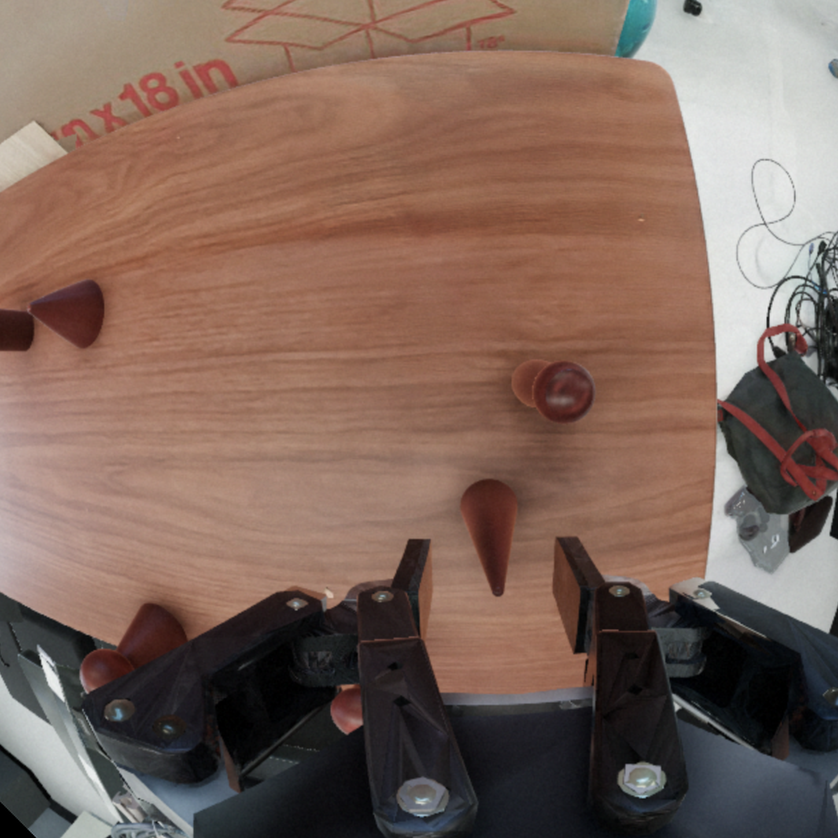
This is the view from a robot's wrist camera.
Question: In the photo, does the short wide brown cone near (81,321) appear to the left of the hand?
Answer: yes

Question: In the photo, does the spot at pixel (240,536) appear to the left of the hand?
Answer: yes

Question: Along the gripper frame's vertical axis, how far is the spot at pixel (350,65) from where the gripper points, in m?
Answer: up by 0.218

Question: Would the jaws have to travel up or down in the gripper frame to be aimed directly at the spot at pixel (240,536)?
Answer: down

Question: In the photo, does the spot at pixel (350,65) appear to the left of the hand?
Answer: yes

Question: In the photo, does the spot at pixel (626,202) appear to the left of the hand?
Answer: no

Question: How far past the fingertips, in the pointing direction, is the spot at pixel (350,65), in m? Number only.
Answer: 0.051

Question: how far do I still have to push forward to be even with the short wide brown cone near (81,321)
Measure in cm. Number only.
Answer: 3.8

